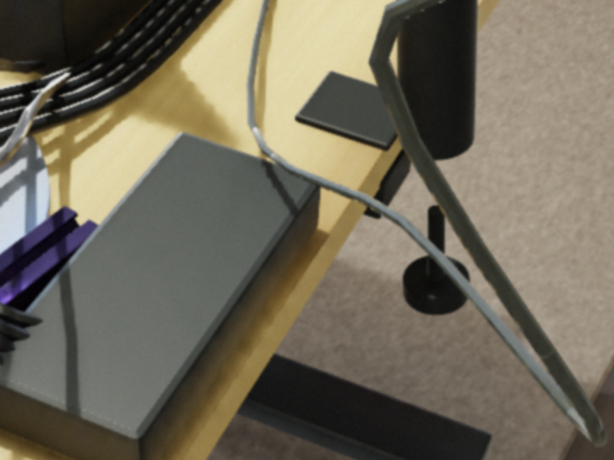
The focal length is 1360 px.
Q1. Where along the depth axis is the power adapter brick seen at [154, 340], counting from the camera?
A1. 58.0cm

Q2. Which is nearer to the camera, would you say: pixel [132, 172] or pixel [381, 322]?
A2. pixel [132, 172]

Q3. Let me know the depth of pixel [181, 154].
A3. 66.9cm

